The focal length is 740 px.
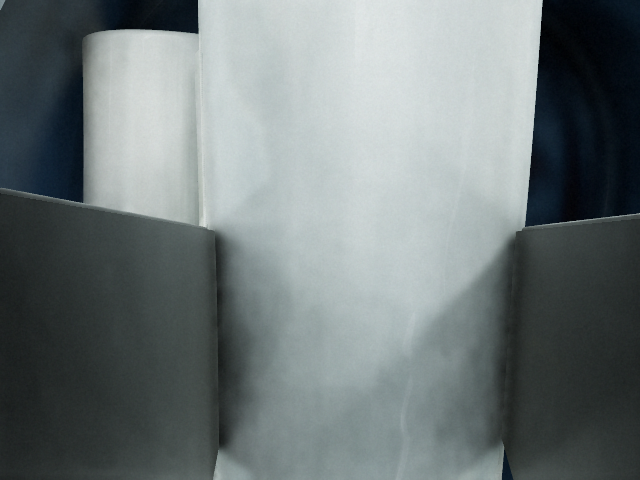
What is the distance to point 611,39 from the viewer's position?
0.156m

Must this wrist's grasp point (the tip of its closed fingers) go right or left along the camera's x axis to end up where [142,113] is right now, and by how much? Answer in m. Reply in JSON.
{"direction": "left", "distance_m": 0.038}

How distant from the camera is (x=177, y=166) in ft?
0.488

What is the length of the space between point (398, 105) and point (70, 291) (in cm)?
3.5

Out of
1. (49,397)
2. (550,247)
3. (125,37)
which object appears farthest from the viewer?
(125,37)

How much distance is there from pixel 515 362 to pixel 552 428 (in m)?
0.010

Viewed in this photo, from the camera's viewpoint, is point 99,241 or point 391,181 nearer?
point 99,241

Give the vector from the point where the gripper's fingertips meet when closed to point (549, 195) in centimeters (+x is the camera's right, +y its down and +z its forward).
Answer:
(5.1, -1.4, 8.7)

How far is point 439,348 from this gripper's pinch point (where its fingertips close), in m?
0.024

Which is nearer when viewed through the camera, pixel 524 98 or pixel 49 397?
pixel 49 397

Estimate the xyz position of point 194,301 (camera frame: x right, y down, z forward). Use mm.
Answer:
(-11, 5, 63)

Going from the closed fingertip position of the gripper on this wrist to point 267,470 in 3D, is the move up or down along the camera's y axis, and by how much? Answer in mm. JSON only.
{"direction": "down", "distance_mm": 19}

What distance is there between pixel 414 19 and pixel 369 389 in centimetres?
3.3

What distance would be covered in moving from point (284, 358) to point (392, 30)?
0.030 m

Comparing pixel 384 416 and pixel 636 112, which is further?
pixel 636 112

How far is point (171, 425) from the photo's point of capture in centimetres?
5.6

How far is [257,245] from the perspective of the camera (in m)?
0.067

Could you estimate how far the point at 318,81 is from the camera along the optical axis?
61mm

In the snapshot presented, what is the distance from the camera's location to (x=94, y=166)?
0.150m

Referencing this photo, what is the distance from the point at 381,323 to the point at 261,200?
1.5 centimetres

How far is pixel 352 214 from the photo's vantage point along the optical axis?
6.4 centimetres

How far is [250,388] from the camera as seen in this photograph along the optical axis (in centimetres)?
7.1

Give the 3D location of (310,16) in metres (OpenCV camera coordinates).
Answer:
(-0.001, -0.018, 0.060)

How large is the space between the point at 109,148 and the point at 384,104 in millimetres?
97

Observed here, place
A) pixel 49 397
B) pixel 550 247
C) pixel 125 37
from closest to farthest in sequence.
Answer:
1. pixel 49 397
2. pixel 550 247
3. pixel 125 37

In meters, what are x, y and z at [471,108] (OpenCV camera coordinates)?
(0.013, -0.011, 0.064)

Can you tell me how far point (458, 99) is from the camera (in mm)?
63
